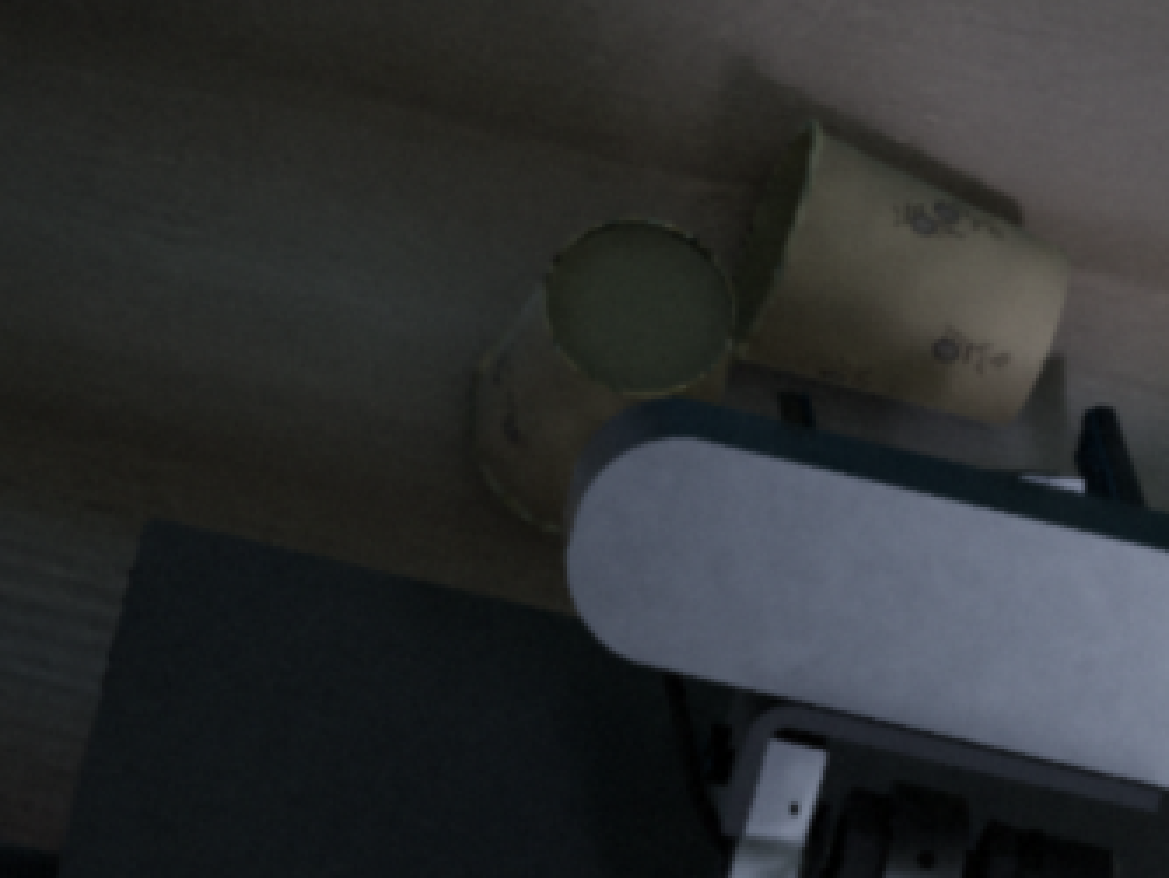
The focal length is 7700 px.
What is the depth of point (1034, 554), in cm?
139.2
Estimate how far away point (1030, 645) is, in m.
1.393
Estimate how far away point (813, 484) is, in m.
1.387
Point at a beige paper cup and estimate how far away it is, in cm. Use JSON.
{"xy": [834, 267], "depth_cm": 214.1}
